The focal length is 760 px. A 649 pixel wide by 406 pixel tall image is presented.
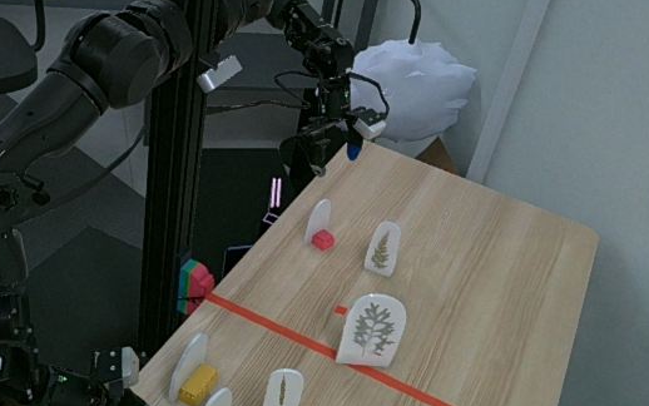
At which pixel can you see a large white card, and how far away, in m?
[373, 326], 1.183 m

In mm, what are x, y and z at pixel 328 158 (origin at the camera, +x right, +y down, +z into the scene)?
(14, -144, 2462)

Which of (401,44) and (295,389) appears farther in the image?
(401,44)

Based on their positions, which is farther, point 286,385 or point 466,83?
point 466,83

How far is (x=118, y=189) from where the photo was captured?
268.3cm

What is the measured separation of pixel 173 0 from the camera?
3.225 feet

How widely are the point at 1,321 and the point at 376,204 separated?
907 millimetres

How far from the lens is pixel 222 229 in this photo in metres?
2.43

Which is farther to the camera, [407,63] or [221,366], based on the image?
[407,63]

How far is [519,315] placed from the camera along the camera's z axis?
1.40 meters

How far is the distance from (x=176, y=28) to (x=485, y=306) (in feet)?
2.55

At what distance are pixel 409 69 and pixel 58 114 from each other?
1407 mm

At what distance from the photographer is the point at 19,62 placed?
2335 mm

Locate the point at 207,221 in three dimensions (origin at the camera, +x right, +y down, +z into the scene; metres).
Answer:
(-0.380, 0.059, 2.452)

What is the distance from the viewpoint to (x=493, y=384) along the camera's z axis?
1.25 metres

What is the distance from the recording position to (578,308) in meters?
1.45

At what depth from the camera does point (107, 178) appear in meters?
2.72

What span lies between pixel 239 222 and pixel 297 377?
1.49 meters
